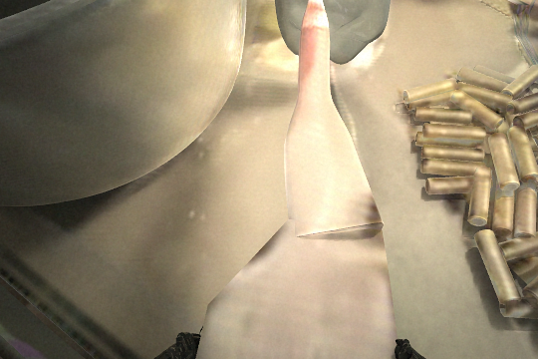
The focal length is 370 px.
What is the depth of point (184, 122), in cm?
18.5
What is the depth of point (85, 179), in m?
0.171
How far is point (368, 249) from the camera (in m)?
0.102
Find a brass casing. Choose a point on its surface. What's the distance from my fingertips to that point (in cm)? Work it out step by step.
Where the fingertips would meet: at (296, 358), depth ≈ 9.4 cm
Brass casing: at (516, 144), depth ≈ 19.0 cm
Forward = object depth - fingertip depth = 19.0 - 9.4 = 9.6 cm
Right of the fingertips ≈ 11.1 cm
Down from the fingertips ≈ -6.3 cm
Total distance = √(forward² + right² + down²) = √(9.6² + 11.1² + (-6.3)²) = 16.0 cm
